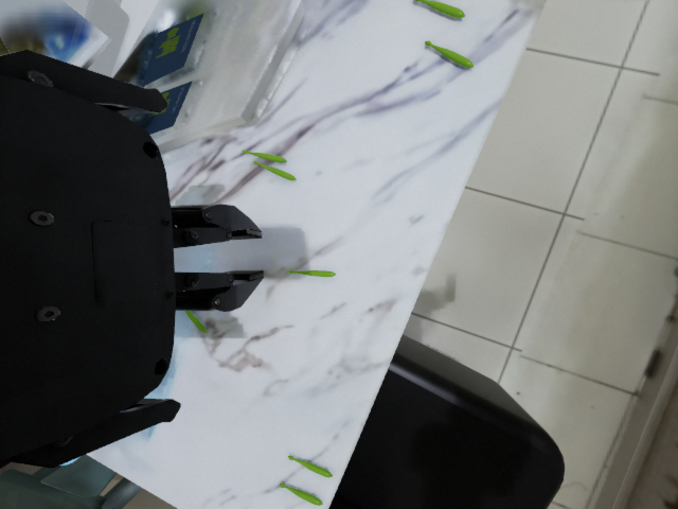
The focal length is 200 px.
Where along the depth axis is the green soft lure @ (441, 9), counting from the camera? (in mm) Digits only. 170
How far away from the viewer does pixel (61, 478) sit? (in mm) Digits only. 414
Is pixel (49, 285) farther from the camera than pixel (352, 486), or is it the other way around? pixel (352, 486)
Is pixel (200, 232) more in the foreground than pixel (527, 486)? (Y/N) Y
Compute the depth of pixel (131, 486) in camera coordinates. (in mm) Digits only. 421
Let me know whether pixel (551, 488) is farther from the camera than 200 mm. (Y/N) Y
